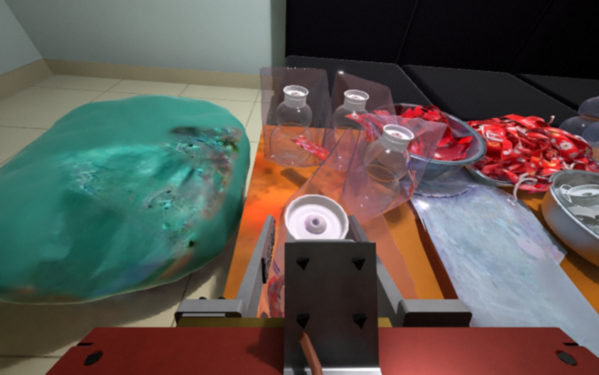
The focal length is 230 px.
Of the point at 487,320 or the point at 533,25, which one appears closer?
the point at 487,320

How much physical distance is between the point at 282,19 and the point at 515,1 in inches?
42.76

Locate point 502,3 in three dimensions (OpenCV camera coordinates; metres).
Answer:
(0.910, -0.823, 1.016)

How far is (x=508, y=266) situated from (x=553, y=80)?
55.26 inches

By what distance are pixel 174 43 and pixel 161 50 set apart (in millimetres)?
100

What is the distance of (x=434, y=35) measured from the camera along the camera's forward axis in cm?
110.4

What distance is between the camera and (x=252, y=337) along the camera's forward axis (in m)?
0.074

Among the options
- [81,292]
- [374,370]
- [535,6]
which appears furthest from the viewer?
[535,6]

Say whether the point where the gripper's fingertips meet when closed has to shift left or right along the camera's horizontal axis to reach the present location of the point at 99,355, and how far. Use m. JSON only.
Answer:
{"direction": "left", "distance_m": 0.070}

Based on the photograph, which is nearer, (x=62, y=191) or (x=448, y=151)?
(x=62, y=191)

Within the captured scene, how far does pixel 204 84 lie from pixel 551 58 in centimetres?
194.7

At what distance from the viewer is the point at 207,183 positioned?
547 millimetres

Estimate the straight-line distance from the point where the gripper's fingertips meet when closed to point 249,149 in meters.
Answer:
0.626

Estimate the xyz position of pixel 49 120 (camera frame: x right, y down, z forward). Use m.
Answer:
(-1.200, -0.320, 1.089)

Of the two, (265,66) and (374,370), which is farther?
(265,66)

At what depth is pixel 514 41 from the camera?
1121mm

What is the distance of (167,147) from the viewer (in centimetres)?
59.6

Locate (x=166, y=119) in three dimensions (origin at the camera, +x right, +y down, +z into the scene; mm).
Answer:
(-403, -207, 688)

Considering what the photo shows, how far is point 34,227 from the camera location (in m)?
0.402

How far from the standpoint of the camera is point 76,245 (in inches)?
16.70

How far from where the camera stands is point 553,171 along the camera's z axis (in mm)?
481

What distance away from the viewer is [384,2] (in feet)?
3.335

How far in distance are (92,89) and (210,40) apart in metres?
0.757

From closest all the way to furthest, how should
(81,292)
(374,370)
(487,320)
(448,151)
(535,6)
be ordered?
(374,370)
(487,320)
(81,292)
(448,151)
(535,6)

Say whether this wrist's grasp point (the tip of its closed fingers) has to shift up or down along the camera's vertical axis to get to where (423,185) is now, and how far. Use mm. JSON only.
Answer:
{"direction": "up", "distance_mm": 36}

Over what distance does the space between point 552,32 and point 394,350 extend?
5.770ft

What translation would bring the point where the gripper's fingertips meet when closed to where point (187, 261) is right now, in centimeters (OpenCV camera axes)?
(-25.8, 13.2, 31.7)
